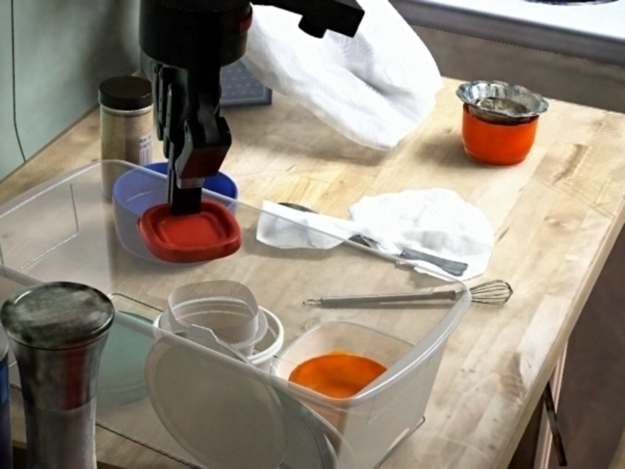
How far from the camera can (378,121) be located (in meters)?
1.549

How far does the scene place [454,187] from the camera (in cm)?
152.5

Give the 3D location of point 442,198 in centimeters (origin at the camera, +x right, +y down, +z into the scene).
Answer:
(11.8, -3.3, 147.0)

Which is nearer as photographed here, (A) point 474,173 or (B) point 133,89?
(B) point 133,89

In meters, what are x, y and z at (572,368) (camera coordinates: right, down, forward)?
(0.338, 0.174, 2.096)

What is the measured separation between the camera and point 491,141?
61.00 inches

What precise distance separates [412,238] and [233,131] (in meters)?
0.270

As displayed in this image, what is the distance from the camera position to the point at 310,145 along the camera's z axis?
158.6cm

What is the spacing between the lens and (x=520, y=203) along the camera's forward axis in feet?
4.933

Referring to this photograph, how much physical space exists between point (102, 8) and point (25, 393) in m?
0.759

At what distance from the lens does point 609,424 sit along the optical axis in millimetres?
2114

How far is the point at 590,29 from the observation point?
1891 mm

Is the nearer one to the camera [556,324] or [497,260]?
[556,324]

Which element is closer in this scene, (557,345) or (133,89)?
(557,345)

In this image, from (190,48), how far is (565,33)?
0.920 m

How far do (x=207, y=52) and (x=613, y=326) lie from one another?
1.105 meters

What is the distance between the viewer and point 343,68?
1.575 meters
